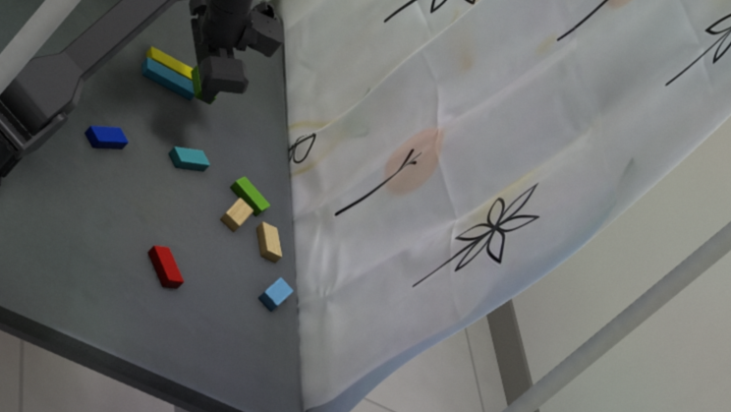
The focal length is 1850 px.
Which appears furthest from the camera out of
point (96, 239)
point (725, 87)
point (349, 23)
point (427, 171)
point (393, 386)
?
point (393, 386)

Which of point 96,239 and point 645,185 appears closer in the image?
point 645,185

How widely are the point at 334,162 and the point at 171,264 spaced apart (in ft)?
1.33

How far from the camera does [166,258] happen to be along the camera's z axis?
2.32 meters

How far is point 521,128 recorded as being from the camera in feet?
7.82

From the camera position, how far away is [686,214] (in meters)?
4.02

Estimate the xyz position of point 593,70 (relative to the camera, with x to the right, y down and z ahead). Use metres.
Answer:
(0.287, -0.170, 2.323)

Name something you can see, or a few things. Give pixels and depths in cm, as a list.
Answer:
- green block (245, 192): 254.7 cm
- wooden block (266, 240): 250.3 cm
- light blue block (276, 288): 244.3 cm
- long blue block (153, 73): 259.0 cm
- red block (164, 261): 231.3 cm

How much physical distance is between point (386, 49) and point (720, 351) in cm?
135.4

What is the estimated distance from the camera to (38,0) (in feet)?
8.32

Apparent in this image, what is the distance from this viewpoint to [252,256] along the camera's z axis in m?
2.48

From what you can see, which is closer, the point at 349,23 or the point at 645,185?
the point at 645,185

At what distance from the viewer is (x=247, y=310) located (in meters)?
2.40

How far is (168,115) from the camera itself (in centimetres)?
257.1

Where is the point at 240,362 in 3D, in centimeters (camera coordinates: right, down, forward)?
(-15.7, 19.5, 231.1)

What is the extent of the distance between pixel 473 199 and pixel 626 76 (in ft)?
0.87

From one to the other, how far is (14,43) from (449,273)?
2.339 ft

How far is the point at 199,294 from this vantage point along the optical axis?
7.699 ft
